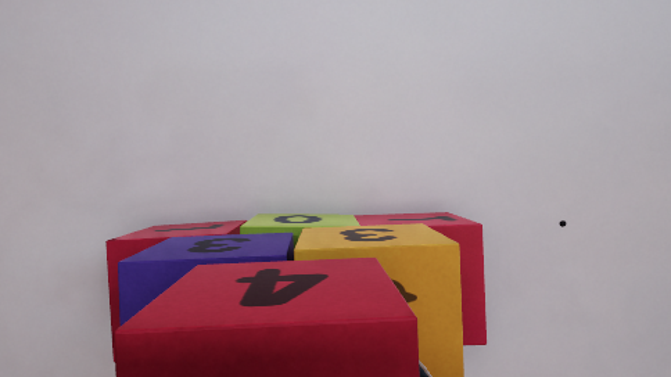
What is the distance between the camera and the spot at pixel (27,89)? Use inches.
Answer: About 8.8 inches.
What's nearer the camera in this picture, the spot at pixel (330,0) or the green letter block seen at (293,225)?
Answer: The green letter block seen at (293,225).
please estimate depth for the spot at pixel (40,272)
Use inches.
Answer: About 8.9 inches.
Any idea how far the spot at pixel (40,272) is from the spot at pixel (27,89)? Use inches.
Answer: About 3.8 inches.
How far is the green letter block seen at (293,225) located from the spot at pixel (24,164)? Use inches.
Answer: About 6.0 inches.
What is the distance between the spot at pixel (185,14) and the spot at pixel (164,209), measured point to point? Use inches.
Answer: About 4.1 inches.
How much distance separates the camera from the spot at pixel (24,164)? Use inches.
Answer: About 8.8 inches.
